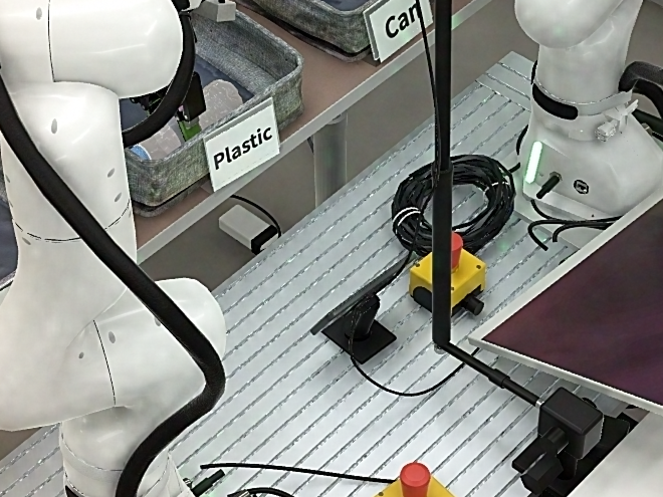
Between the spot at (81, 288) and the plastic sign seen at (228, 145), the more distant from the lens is the plastic sign seen at (228, 145).
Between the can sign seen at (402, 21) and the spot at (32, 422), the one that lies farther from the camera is the can sign seen at (402, 21).
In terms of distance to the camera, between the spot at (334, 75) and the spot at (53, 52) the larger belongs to the spot at (334, 75).
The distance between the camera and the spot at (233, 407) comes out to 2.17 m.
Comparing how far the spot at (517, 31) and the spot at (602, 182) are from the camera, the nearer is the spot at (602, 182).
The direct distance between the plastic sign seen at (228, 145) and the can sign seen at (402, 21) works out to 0.34 m.
